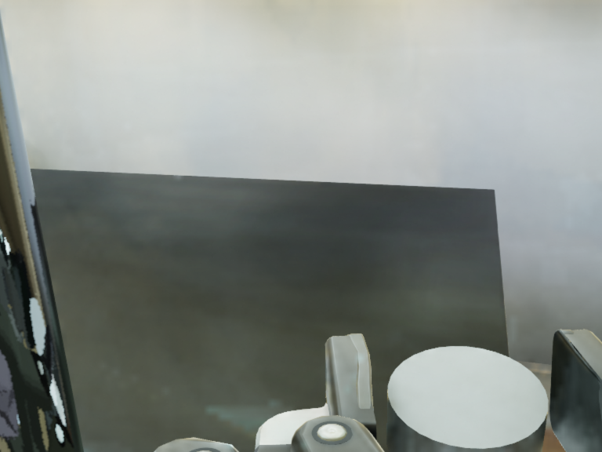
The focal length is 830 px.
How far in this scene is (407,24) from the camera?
2.720 feet

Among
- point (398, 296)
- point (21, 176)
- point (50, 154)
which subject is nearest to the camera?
point (21, 176)

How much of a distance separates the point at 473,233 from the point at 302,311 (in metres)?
0.164

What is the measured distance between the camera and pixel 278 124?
913 millimetres

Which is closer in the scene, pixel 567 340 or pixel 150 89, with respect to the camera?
pixel 567 340

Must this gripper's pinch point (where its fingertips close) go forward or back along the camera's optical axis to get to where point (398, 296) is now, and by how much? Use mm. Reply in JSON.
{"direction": "forward", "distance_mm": 385}

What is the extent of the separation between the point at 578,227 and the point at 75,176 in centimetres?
52.2

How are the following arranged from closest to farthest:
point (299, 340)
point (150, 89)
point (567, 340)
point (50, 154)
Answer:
point (567, 340) < point (299, 340) < point (150, 89) < point (50, 154)

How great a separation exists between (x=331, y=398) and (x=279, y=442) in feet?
0.047

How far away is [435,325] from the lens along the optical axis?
522 millimetres

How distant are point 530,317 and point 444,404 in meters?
0.835

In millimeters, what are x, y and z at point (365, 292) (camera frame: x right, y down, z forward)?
(44, 45, 558)

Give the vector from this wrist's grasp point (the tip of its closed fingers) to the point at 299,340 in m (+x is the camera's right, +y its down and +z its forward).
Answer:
(-0.033, 0.040, 0.345)

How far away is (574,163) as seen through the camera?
2.802 feet

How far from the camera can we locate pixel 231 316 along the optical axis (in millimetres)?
537

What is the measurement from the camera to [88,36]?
91.9 cm

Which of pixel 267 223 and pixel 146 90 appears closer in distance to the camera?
pixel 267 223

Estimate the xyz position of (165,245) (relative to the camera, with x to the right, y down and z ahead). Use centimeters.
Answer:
(-10.3, 1.5, 62.4)

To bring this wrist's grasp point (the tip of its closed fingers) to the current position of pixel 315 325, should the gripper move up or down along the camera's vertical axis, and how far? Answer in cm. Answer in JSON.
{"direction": "down", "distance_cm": 3.3}

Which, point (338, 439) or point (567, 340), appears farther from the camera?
point (567, 340)

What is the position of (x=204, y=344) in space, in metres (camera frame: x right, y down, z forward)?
(-0.059, 0.073, 0.511)

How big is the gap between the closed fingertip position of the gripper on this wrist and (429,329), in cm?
35.5

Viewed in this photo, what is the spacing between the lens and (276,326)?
52.6cm

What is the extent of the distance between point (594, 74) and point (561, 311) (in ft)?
0.907

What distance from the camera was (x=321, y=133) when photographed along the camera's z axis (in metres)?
0.906

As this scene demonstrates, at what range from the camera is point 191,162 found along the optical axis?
96.2 centimetres

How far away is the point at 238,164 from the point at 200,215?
11.36 inches
